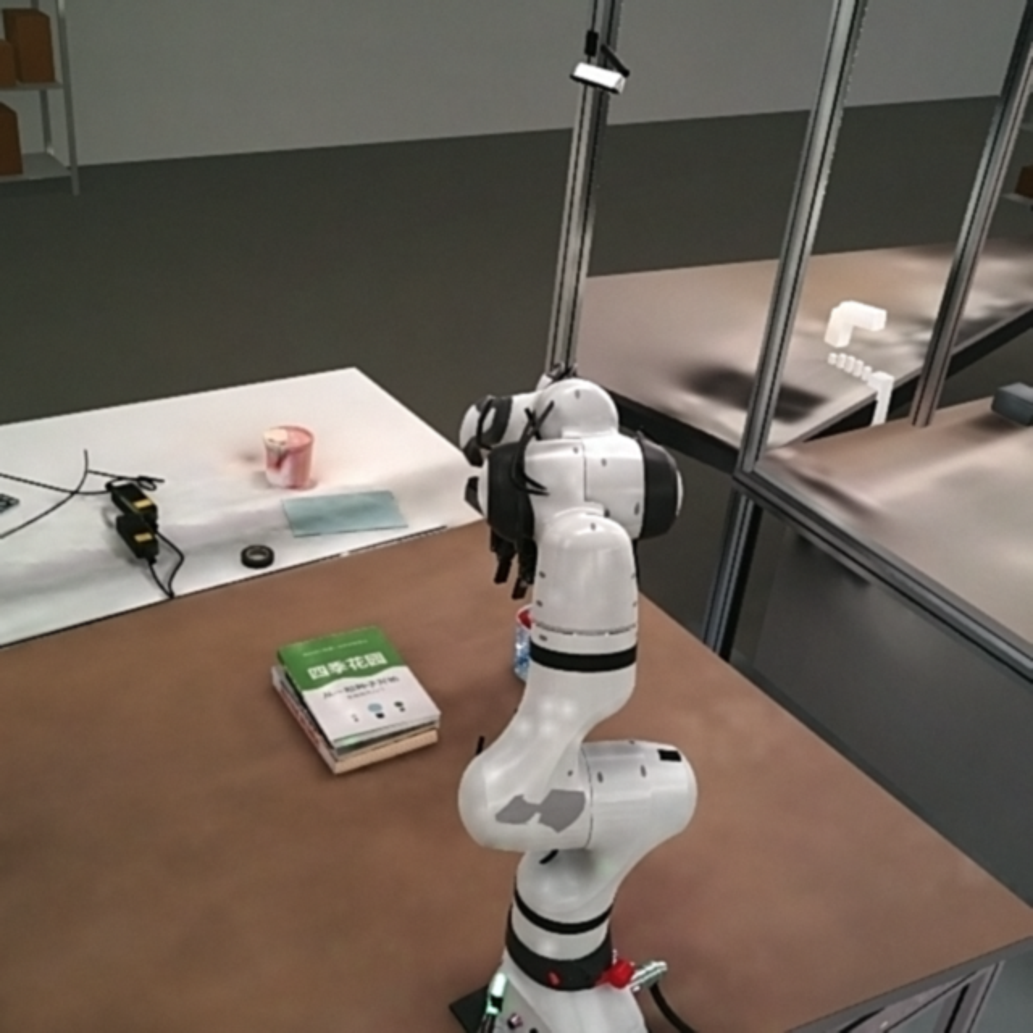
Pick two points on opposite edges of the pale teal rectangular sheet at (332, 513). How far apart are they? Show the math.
Physical size ~ 22.1 cm
Edges: (287, 518), (399, 508)
Size in the image = sqrt((399 - 287)**2 + (518 - 508)**2) = 112 px
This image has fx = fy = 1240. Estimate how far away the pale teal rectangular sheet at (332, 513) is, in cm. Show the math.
Depth = focal length * physical size / size in the image = 1240 * 22.1 / 112 = 244.7 cm
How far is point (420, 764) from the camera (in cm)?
185.0
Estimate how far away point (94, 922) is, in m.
1.547
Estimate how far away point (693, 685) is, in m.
2.079
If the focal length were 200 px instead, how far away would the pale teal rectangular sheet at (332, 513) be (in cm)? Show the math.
Depth = focal length * physical size / size in the image = 200 * 22.1 / 112 = 39.5 cm
